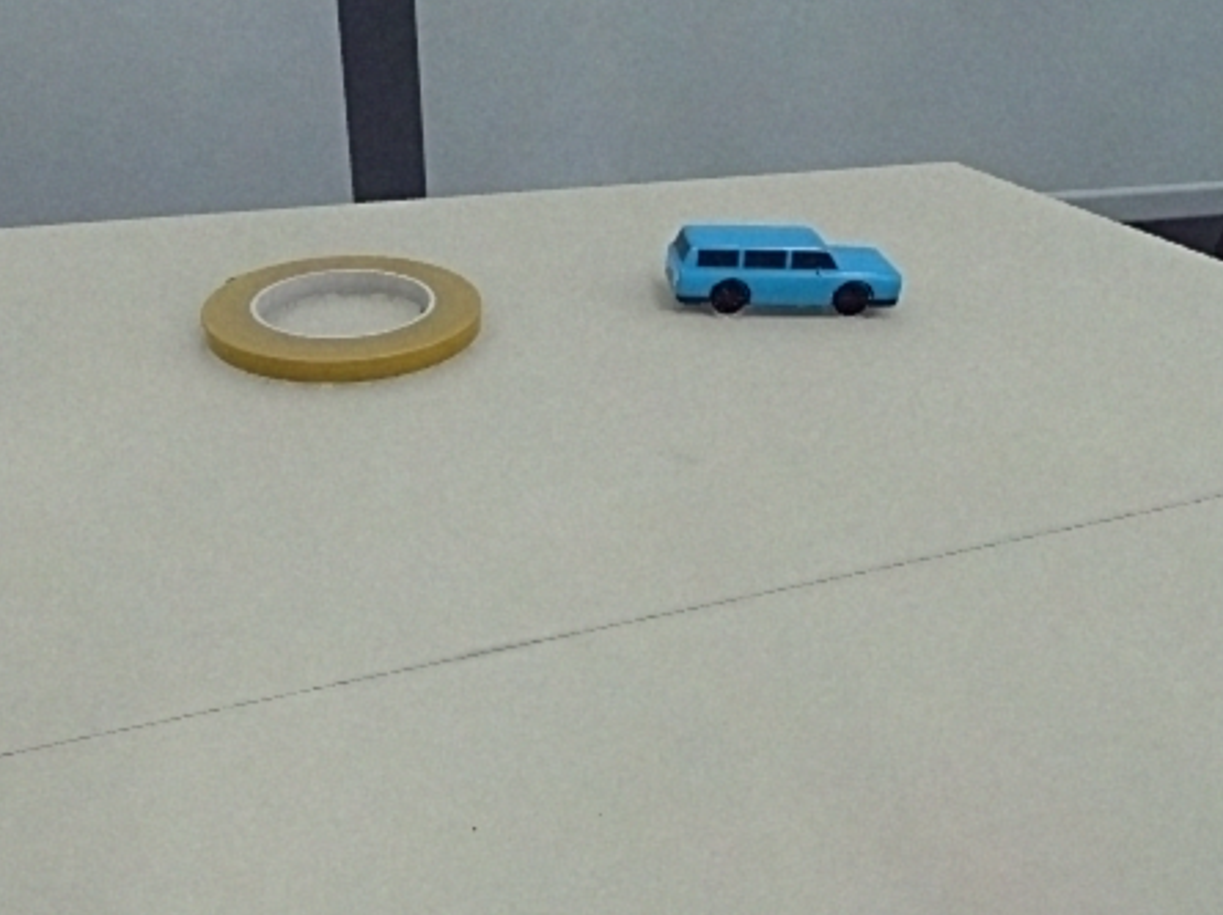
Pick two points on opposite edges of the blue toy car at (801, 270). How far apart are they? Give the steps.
Physical size ≈ 10.4 cm
Edge pixels: (665, 270), (898, 270)
Apparent size = 898 - 665 = 233 px
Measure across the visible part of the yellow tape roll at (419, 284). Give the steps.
Physical size ≈ 11.3 cm
Edge pixels: (200, 320), (480, 320)
Apparent size = 480 - 200 = 280 px
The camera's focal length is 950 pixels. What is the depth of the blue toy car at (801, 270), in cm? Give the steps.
Distance = focal length × physical size / apparent size = 950 × 10.4 / 233 = 42.4 cm
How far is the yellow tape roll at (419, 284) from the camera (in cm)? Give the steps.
Distance = focal length × physical size / apparent size = 950 × 11.3 / 280 = 38.3 cm
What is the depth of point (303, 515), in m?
0.291
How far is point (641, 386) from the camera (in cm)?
37.1
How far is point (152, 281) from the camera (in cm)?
45.0
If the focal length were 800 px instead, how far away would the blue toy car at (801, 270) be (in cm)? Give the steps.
Distance = focal length × physical size / apparent size = 800 × 10.4 / 233 = 35.7 cm
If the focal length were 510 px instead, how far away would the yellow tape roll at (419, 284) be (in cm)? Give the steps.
Distance = focal length × physical size / apparent size = 510 × 11.3 / 280 = 20.6 cm
